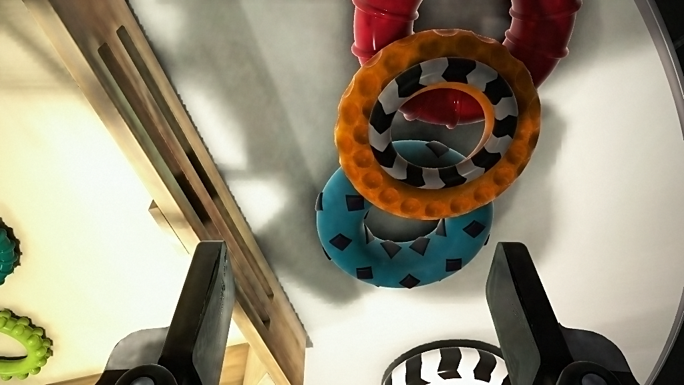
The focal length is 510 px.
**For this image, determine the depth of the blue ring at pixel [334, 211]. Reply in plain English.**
Somewhere near 26.1 cm.

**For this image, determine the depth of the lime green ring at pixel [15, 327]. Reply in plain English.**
Somewhere near 33.0 cm.

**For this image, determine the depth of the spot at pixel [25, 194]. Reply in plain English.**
Somewhere near 28.0 cm.

